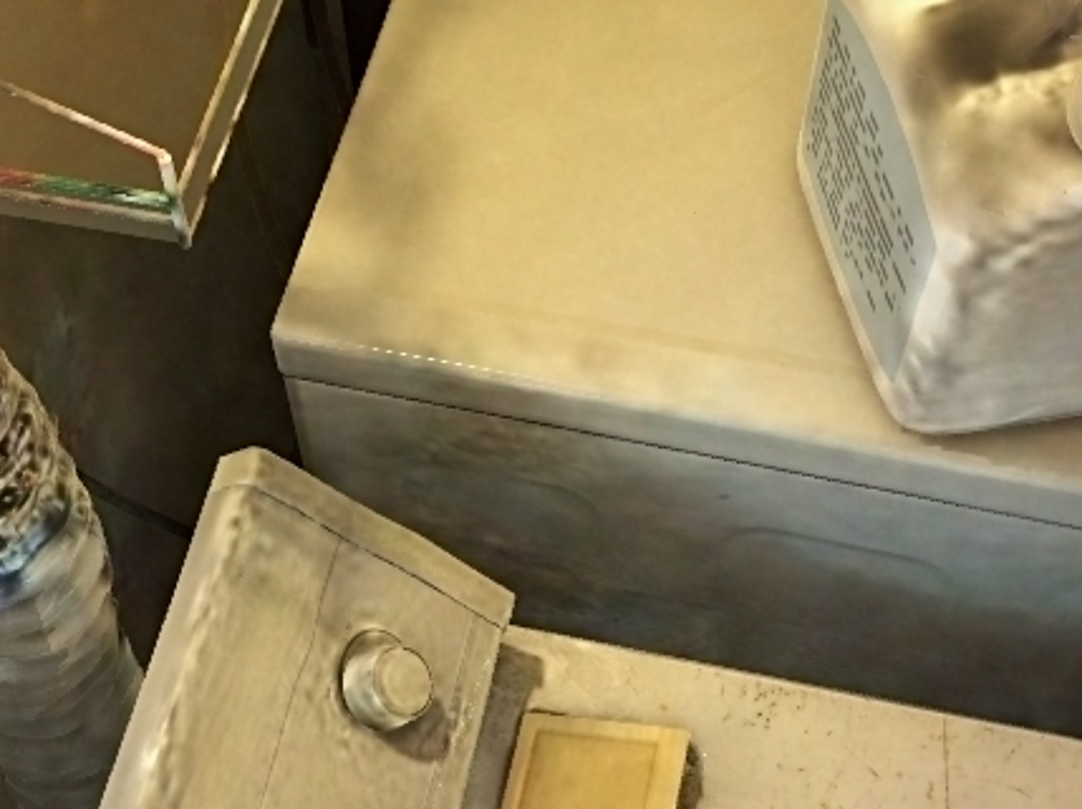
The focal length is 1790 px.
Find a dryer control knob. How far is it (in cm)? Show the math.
Location: (392, 671)
Edges: (343, 688), (433, 688)
Apparent span = 433 - 343 = 90 px
Actual span ≈ 4.3 cm
Distance = focal length × actual span / apparent span = 1790 × 4.3 / 90 = 85.5 cm
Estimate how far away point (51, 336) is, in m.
1.36
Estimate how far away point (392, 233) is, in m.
1.01
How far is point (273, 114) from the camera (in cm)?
182.9
